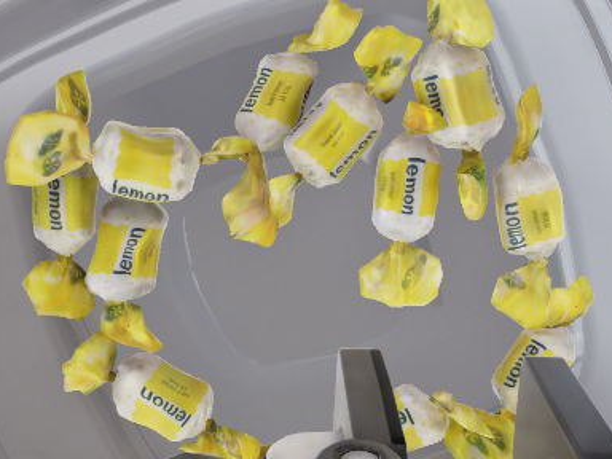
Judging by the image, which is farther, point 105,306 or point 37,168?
point 105,306

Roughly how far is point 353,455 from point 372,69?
0.119 m

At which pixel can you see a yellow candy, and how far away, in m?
[455, 78], 0.219 m

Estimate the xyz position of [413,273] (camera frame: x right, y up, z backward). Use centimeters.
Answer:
(2.6, -1.1, -23.6)

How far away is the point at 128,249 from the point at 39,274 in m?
0.022

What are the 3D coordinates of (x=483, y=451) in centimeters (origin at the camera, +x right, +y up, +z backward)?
(4.5, -5.6, -24.9)

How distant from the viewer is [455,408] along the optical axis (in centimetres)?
24.7

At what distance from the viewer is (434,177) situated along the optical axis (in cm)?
23.2

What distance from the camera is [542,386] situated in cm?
15.4

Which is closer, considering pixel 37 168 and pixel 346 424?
pixel 346 424

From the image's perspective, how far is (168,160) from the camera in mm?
222

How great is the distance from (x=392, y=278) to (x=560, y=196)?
44mm

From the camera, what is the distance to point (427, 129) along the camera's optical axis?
0.740 ft

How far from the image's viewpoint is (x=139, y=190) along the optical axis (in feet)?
0.731

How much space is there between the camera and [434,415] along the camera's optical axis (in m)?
0.246

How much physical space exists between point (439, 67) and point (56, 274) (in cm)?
10.3

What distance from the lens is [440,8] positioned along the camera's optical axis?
0.737 ft

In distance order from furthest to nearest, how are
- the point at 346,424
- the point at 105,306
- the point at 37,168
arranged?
the point at 105,306
the point at 37,168
the point at 346,424

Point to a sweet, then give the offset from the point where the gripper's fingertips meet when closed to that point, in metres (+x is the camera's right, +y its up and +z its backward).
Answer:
(413, 192), offset (0.001, 0.039, -0.062)
